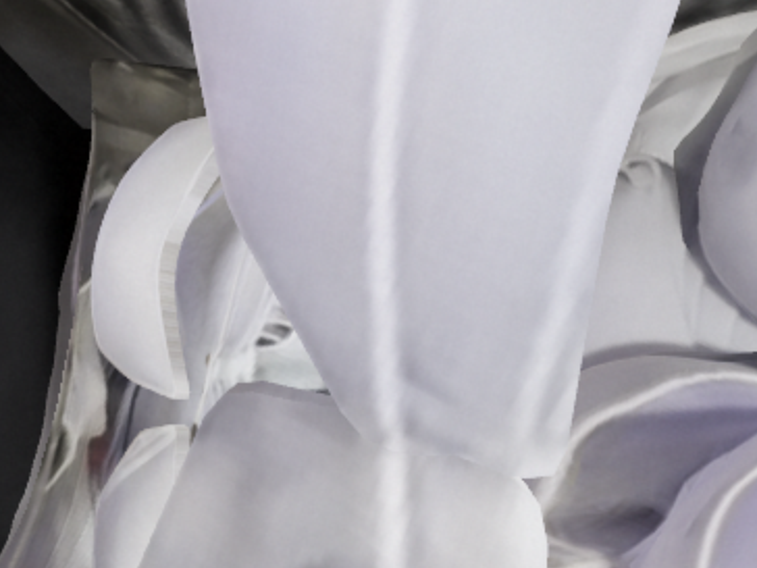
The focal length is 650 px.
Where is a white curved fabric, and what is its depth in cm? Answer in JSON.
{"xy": [152, 360], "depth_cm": 24.3}
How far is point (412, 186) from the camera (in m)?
0.063
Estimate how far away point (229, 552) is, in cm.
7.3
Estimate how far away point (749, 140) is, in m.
0.173
